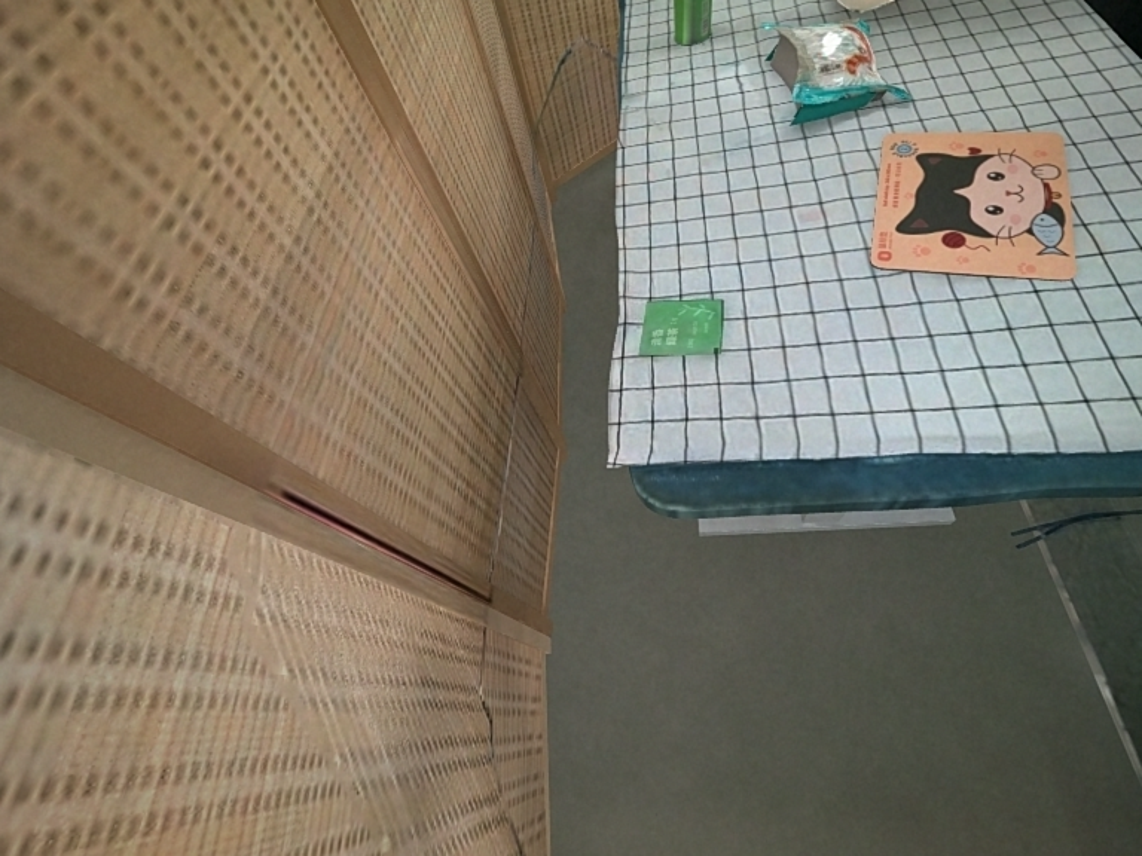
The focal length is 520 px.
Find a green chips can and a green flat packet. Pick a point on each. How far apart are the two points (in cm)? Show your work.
Green chips can: at (698, 30), depth ~ 94.2 cm
Green flat packet: at (699, 330), depth ~ 64.4 cm
Offset across the image ~ 60.5 cm
Depth offset = 94.2 - 64.4 = 29.8 cm
Distance = sqrt(offset across the image**2 + depth offset**2) = sqrt(60.5**2 + 29.8**2) = 67.4 cm
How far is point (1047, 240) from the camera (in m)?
0.602
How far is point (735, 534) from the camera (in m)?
1.223
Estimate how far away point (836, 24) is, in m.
0.824
